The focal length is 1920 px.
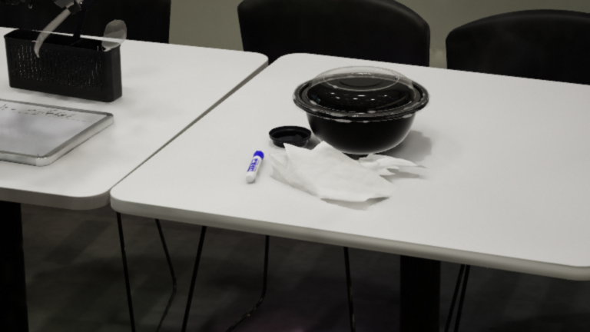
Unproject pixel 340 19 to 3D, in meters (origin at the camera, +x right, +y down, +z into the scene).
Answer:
(0.105, -0.337, 4.426)

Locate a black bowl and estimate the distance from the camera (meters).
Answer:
(382, 118), 3.546 meters

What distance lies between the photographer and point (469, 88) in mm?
3988

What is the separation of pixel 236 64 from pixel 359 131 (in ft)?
2.146

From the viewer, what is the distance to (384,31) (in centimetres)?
437.8

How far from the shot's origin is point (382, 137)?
359.3cm

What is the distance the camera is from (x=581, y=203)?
3.402 m

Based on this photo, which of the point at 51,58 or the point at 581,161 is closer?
the point at 581,161

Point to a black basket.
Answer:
(87, 60)

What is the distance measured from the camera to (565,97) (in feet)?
12.895

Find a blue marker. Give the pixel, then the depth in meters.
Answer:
(254, 167), 3.528 meters

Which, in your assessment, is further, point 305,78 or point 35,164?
point 305,78

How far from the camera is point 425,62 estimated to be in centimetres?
429.9

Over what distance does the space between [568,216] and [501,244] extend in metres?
0.176

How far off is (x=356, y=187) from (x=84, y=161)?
1.736 feet

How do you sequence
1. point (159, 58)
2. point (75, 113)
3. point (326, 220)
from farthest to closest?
point (159, 58) > point (75, 113) > point (326, 220)

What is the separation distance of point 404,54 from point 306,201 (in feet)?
3.333

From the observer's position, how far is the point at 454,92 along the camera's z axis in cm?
396.6

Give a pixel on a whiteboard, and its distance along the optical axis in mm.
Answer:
(67, 131), 3724 mm

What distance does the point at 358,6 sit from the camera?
4.397 m

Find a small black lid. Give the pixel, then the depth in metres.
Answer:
(299, 133), 3.721 metres

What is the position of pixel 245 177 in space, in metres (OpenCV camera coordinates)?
(-0.090, 0.022, 3.499)

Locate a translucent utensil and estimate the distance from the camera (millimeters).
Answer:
(117, 28), 3837 millimeters
